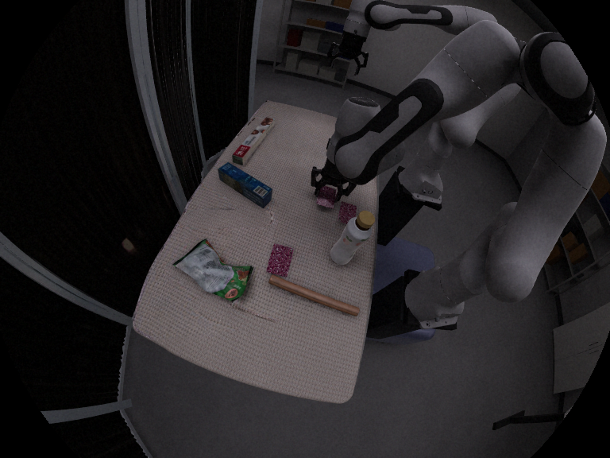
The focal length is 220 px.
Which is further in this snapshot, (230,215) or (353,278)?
(230,215)

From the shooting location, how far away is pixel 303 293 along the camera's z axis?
52.7 cm

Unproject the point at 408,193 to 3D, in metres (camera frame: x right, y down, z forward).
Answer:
(0.411, -0.140, 0.805)

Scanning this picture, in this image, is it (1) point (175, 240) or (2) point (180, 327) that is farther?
(1) point (175, 240)

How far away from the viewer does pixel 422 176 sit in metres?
0.74

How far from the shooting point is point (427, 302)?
0.49m

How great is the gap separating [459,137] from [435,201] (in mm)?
355

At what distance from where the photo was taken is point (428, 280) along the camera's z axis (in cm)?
50.9

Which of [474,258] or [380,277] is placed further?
[380,277]

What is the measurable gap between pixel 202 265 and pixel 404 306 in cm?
56.3

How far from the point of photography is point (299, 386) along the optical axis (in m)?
0.42

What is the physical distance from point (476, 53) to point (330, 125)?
887 millimetres

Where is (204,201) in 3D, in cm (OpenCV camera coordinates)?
(-31.6, -8.6, 64.4)

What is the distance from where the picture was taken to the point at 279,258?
589 millimetres

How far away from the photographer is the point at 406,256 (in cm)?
114.5

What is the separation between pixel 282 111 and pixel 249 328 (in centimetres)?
98.1

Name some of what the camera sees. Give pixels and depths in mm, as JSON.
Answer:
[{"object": "blue box", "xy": [229, 172], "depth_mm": 654}, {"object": "white bottle", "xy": [352, 235], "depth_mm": 483}, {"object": "brown wooden rolling pin", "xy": [279, 283], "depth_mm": 529}, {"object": "pink patterned card", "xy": [322, 200], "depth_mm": 696}, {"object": "pink patterned rectangle", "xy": [345, 210], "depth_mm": 721}]

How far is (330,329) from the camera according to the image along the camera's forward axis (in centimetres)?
51.1
